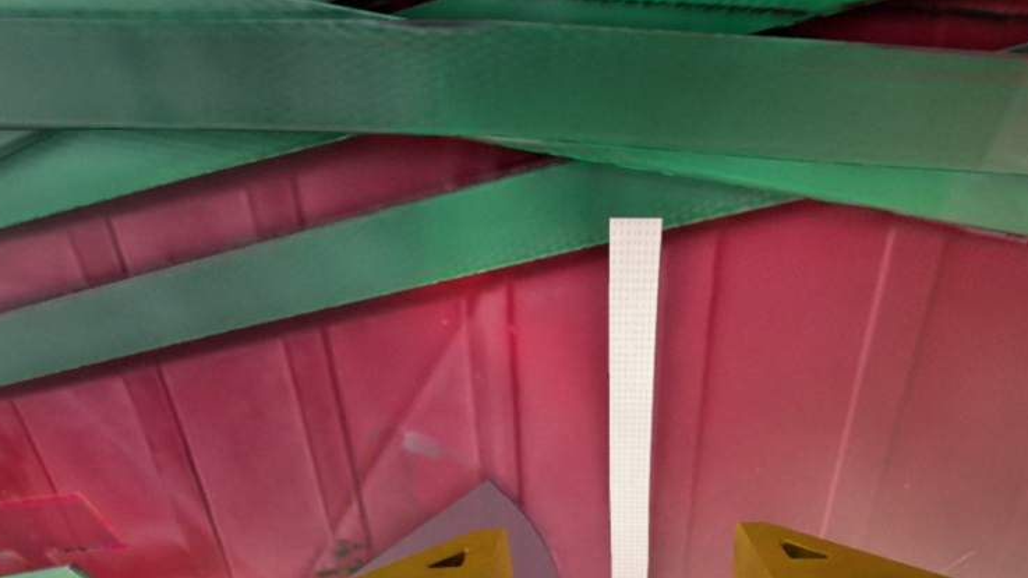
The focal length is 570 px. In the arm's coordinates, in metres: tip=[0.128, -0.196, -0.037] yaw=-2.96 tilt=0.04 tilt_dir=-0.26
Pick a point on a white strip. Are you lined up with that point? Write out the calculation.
White strip: pixel (638, 365)
Spot straight below the gripper: (618, 437)
Gap right in the image ≈ 0.004 m
Gap up in the image ≈ 0.018 m
Image right, in the arm's axes = (cos(yaw), sin(yaw)) = (cos(-2.96), sin(-2.96)) = (-0.984, -0.181)
Image up, in the arm's axes = (-sin(yaw), cos(yaw)) = (0.181, -0.984)
Move = gap right * image right + gap up * image up = 0.004 * (-0.984, -0.181) + 0.018 * (0.181, -0.984) = (-0.001, -0.018) m
Goal = tip + move = (0.128, -0.196) + (-0.001, -0.018) = (0.127, -0.214) m
Distance to move = sqrt((-0.001)^2 + (-0.018)^2) = 0.018 m
Lined up (within 0.02 m)? 0.018 < 0.02, so yes
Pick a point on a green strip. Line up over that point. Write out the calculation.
Green strip: pixel (681, 95)
Spot straight below the gripper: (618, 437)
Gap right in the image ≈ 0.012 m
Gap up in the image ≈ 0.064 m
Image right, in the arm's axes = (cos(yaw), sin(yaw)) = (cos(-2.96), sin(-2.96)) = (-0.984, -0.181)
Image up, in the arm's axes = (-sin(yaw), cos(yaw)) = (0.181, -0.984)
Move = gap right * image right + gap up * image up = 0.012 * (-0.984, -0.181) + 0.064 * (0.181, -0.984) = (0.000, -0.065) m
Goal = tip + move = (0.128, -0.196) + (0.000, -0.065) = (0.128, -0.261) m
Distance to move = sqrt(0.000^2 + (-0.065)^2) = 0.065 m
Lined up to begin with (within 0.02 m)? 0.065 >= 0.02, so no
